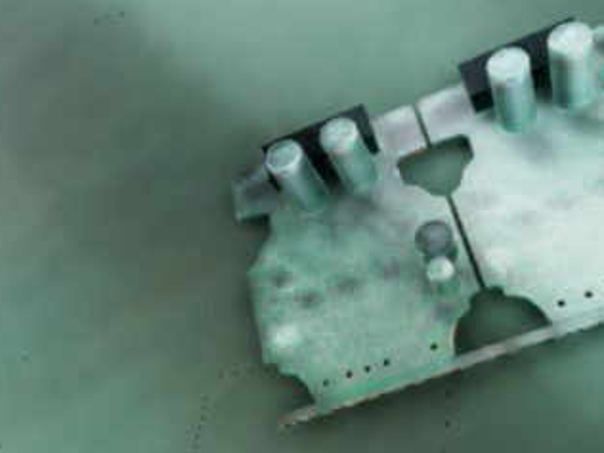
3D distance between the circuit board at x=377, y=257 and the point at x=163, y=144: 9.4cm
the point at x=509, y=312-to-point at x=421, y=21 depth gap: 5.6cm
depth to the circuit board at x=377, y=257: 19.6cm
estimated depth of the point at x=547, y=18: 21.9cm
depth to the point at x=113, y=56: 28.3cm
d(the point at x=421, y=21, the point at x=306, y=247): 8.5cm
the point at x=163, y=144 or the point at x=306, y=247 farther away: the point at x=163, y=144
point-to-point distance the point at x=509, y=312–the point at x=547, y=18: 9.4cm
